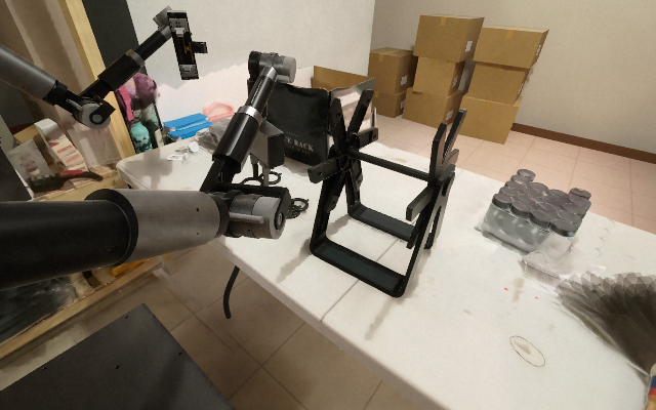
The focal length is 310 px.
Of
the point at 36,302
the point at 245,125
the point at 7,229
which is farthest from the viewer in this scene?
the point at 36,302

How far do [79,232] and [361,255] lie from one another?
53.9 centimetres

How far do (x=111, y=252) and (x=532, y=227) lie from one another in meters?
0.77

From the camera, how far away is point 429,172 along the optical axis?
19.86 inches

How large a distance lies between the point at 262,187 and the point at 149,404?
699 millimetres

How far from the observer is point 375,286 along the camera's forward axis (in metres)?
0.62

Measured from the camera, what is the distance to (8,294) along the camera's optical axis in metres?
1.09

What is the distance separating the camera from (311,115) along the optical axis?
0.94m

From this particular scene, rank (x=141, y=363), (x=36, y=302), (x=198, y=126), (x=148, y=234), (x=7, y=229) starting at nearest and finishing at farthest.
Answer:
(x=7, y=229)
(x=148, y=234)
(x=141, y=363)
(x=36, y=302)
(x=198, y=126)

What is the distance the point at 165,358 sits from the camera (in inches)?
33.80

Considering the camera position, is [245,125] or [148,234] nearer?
[148,234]

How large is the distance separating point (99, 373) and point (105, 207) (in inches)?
33.54

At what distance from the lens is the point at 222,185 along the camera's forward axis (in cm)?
47.2

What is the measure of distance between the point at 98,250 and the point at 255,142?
21.12 inches

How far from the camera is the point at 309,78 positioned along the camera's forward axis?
119.6 cm

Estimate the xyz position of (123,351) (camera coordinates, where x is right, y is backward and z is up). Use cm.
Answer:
(-58.1, -87.1, -41.5)

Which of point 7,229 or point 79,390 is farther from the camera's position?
point 79,390

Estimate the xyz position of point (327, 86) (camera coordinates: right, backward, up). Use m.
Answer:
(-0.002, -1.200, 0.463)

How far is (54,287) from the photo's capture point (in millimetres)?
1207

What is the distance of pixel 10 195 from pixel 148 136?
43.01 inches

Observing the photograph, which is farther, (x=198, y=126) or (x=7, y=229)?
(x=198, y=126)

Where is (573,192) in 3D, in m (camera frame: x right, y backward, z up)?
(0.615, -0.768, 0.032)

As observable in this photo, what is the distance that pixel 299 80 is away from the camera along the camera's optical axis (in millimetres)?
1153
